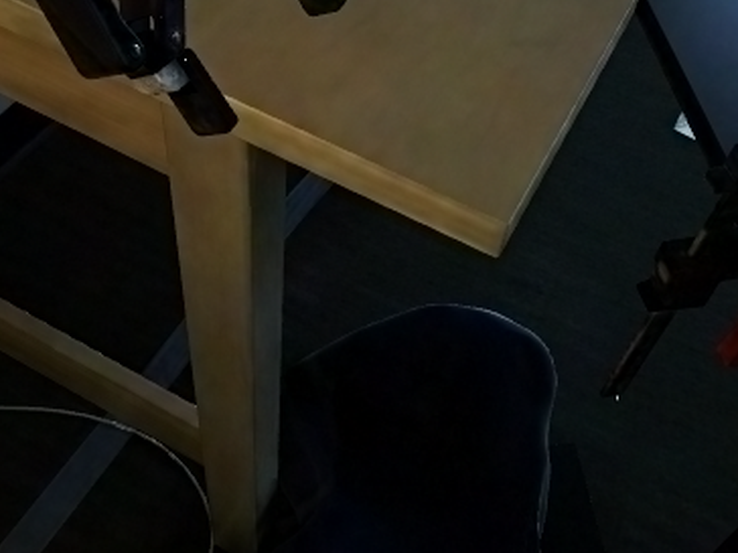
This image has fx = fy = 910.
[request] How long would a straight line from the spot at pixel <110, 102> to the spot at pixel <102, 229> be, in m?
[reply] Approximately 0.84 metres
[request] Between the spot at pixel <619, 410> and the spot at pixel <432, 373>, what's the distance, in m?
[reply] Approximately 0.41 metres
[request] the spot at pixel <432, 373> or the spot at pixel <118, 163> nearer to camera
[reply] The spot at pixel <432, 373>
